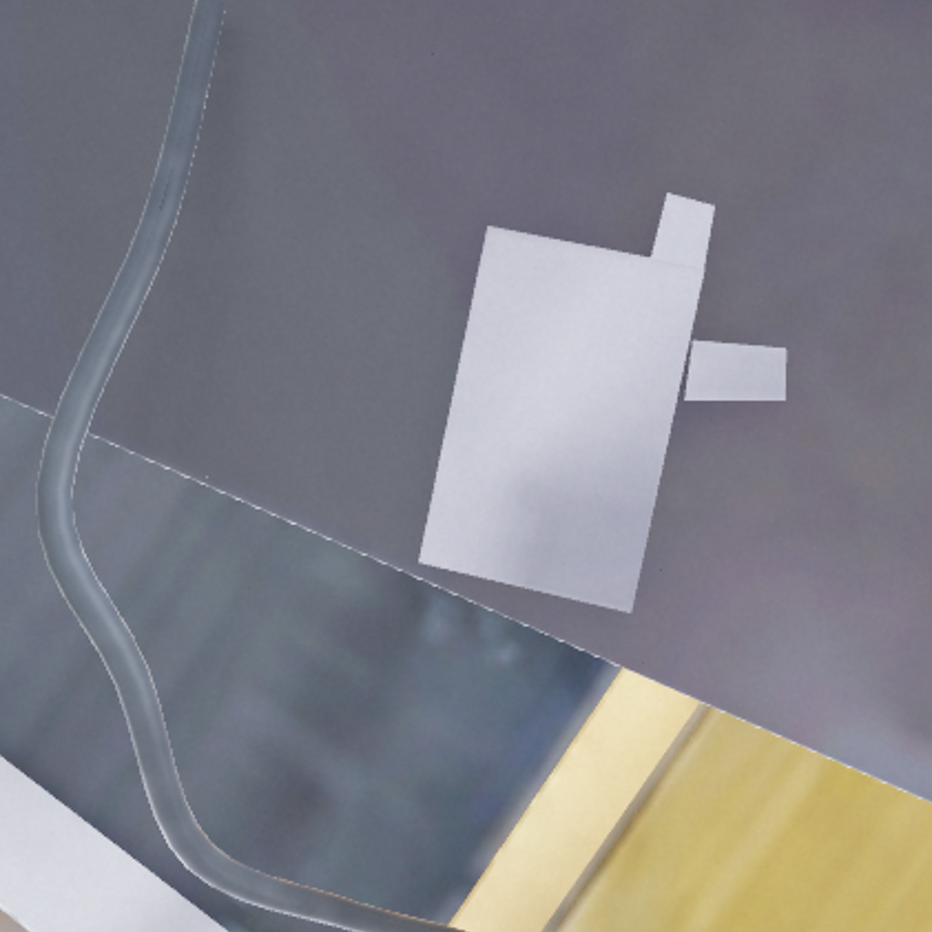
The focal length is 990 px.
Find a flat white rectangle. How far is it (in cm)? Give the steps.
Position in the image: (545, 375)
Endpoints: (524, 586), (596, 248)
Size in the image = √((596 - 524)² + (586 - 248)²) = 346 px
Physical size ≈ 5.5 cm
Depth = focal length · physical size / size in the image = 990 · 5.5 / 346 = 15.7 cm
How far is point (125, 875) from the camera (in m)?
0.853
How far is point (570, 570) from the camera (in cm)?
15.6
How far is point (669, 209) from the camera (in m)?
0.160
